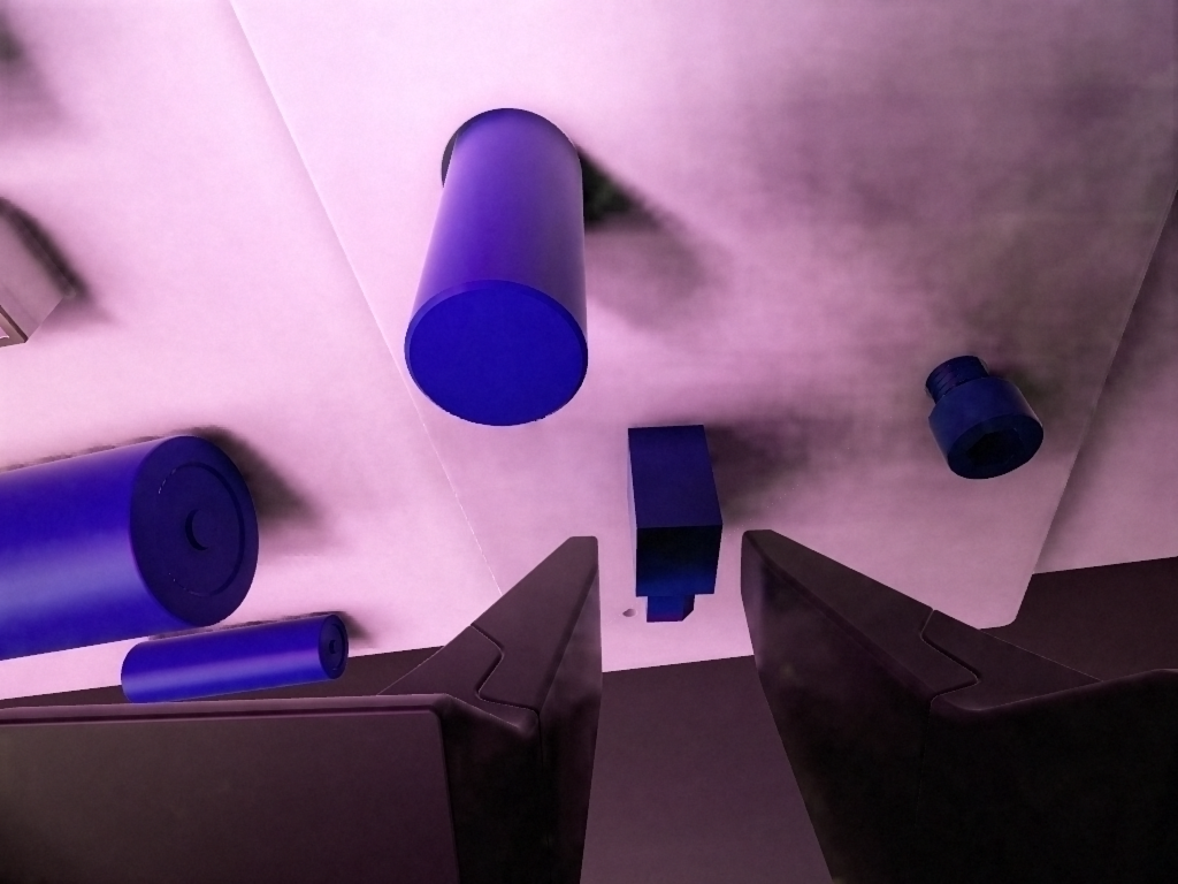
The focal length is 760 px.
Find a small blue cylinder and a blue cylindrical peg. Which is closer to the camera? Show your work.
Small blue cylinder: at (255, 663), depth ≈ 17.1 cm
Blue cylindrical peg: at (500, 233), depth ≈ 6.7 cm
Depths: 6.7 < 17.1
Answer: blue cylindrical peg
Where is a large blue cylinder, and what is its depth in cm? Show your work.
Pixel: (196, 539)
Endpoints: (105, 450), (136, 638)
Size in pixels = √((136 − 105)² + (638 − 450)²) = 191 px
True size ≈ 3.1 cm
Depth = focal length × true size ÷ size in pixels = 760 × 3.1 ÷ 191 = 12.3 cm
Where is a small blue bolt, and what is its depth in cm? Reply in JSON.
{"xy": [988, 408], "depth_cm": 10.3}
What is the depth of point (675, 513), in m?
0.11
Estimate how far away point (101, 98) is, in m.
0.10
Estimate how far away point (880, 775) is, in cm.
6.8
